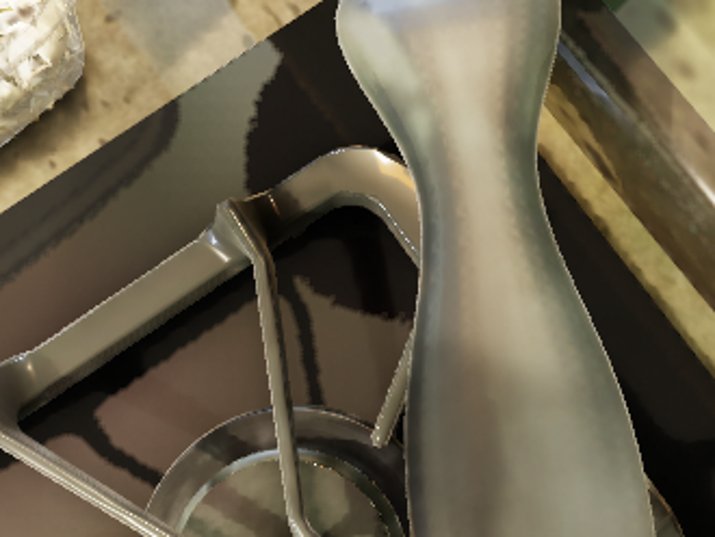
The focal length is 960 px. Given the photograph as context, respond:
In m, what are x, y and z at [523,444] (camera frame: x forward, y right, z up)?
(0.130, 0.023, -0.024)

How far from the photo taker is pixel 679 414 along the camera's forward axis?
34.1 centimetres

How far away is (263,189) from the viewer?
1.229 ft

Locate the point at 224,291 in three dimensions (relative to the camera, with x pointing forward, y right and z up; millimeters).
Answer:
(366, -51, -9)

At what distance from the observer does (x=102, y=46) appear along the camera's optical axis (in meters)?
0.401

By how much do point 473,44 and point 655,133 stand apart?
63mm

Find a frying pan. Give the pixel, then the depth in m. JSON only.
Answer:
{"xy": [460, 109], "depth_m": 0.148}

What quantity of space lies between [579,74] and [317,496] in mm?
176

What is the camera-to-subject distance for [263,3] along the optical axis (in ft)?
1.312

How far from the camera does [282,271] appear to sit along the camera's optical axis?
1.201 feet

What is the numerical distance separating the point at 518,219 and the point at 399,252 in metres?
0.222

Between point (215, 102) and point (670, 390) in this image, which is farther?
point (215, 102)

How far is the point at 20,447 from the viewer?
30.3cm

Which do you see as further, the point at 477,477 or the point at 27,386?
the point at 27,386

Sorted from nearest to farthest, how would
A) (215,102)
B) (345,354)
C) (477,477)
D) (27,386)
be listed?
1. (477,477)
2. (27,386)
3. (345,354)
4. (215,102)

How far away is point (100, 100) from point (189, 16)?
5.0cm

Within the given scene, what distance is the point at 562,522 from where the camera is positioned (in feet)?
0.416

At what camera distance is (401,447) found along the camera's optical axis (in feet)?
1.128
